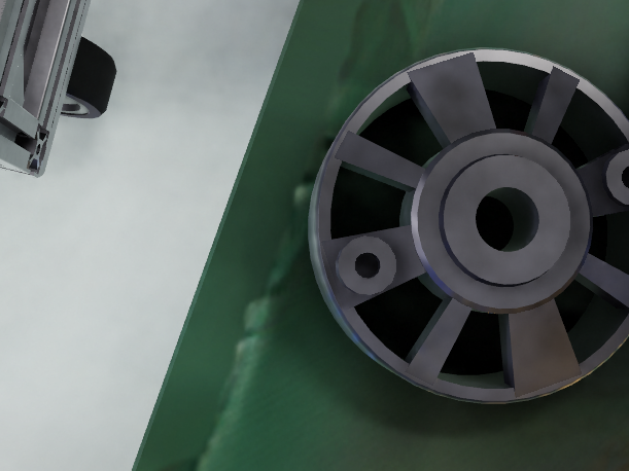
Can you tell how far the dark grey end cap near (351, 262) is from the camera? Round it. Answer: Around 16 centimeters.
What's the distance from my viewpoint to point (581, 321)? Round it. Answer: Around 19 centimeters.
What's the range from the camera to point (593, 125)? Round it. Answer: Around 18 centimeters.
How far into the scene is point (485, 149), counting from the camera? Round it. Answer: Around 16 centimeters.
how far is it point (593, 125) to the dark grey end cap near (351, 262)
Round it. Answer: Around 7 centimeters.
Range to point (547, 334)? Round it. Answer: Around 17 centimeters.
